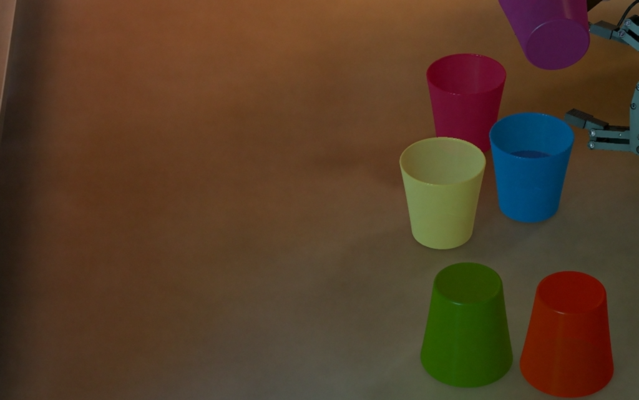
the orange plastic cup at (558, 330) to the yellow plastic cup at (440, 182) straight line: 27cm.
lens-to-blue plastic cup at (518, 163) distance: 152cm.
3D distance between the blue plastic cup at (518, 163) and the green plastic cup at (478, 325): 22cm.
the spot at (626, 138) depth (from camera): 135cm.
